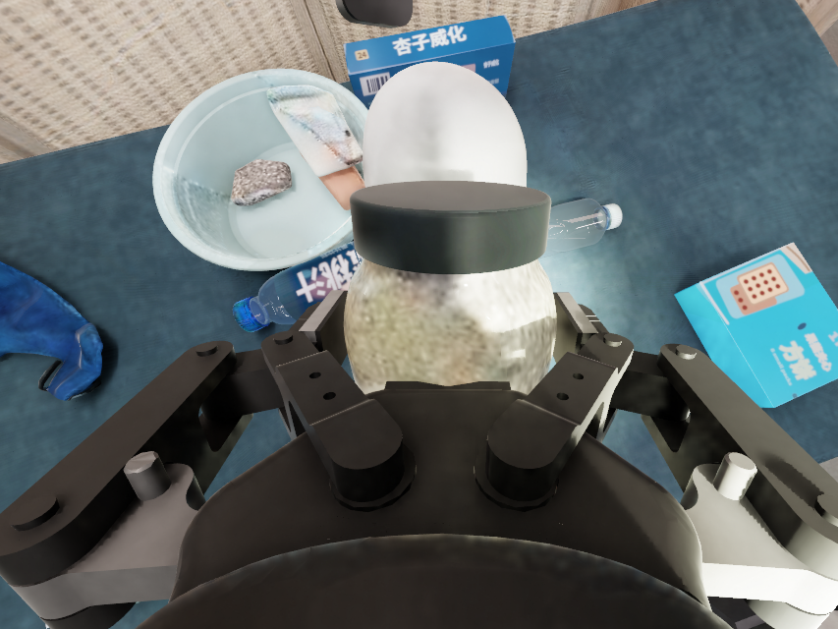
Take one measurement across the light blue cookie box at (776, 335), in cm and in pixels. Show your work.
Physical span: about 16.0 cm
Edge pixels: (737, 266), (809, 391)
Span in pixels = sqrt((809 - 737)^2 + (391 - 266)^2) = 144 px
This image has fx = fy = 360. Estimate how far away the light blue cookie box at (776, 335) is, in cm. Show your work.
Depth = focal length * physical span / span in pixels = 360 * 16.0 / 144 = 40.0 cm
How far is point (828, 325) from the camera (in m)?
0.424
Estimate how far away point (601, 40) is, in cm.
58.0
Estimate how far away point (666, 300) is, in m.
0.482
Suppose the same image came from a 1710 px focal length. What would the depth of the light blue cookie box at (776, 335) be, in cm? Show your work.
Depth = focal length * physical span / span in pixels = 1710 * 16.0 / 144 = 190.0 cm
